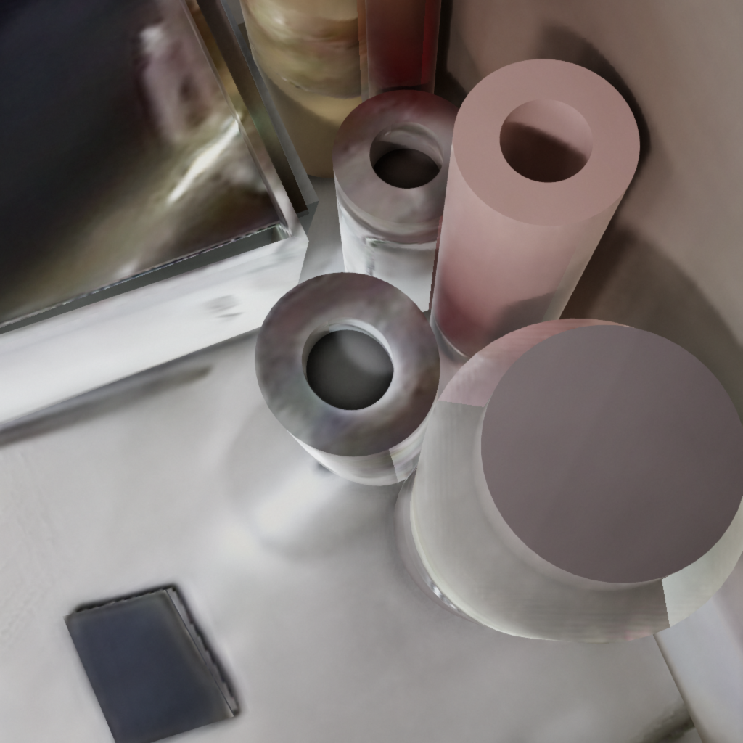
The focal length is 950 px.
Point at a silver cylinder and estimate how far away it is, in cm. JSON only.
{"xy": [336, 348], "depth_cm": 25.5}
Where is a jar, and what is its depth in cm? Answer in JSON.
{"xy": [645, 524], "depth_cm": 14.8}
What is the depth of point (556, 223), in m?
0.158
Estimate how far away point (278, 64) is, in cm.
26.7
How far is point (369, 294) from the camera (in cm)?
24.3
